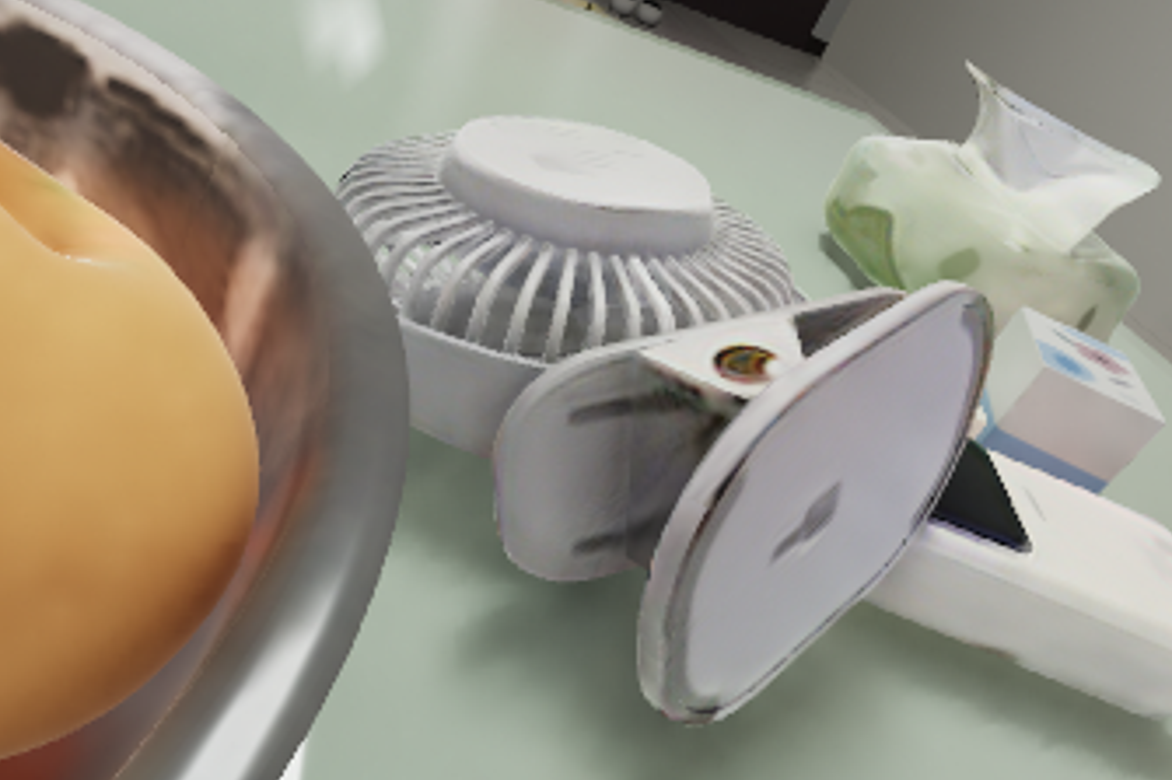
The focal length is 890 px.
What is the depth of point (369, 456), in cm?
10.2
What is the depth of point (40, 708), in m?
0.076
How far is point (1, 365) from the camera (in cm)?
6.8
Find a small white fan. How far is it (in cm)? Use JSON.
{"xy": [592, 372], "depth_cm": 18.4}
